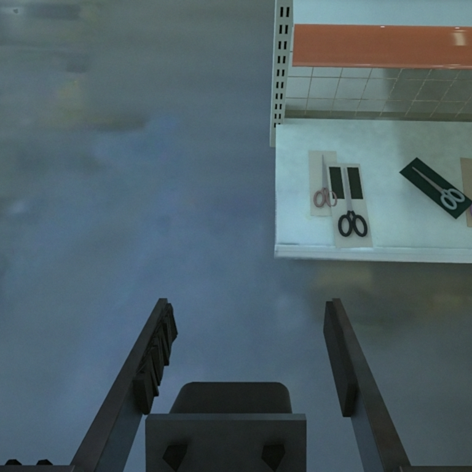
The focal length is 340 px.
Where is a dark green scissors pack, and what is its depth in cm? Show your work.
Location: (457, 200)
Opposite edges: (408, 164), (464, 210)
Span in pixels = √((464 - 408)² + (210 - 164)²) = 72 px
Physical span ≈ 16.5 cm
Distance = focal length × physical span / span in pixels = 340 × 16.5 / 72 = 77.9 cm
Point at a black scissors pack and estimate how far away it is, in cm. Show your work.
Location: (355, 208)
Opposite edges: (331, 207), (366, 202)
Span in pixels = √((366 - 331)² + (207 - 202)²) = 35 px
Physical span ≈ 8.4 cm
Distance = focal length × physical span / span in pixels = 340 × 8.4 / 35 = 81.6 cm
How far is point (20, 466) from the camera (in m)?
0.09
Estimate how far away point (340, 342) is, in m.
0.14
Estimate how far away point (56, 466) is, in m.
0.09
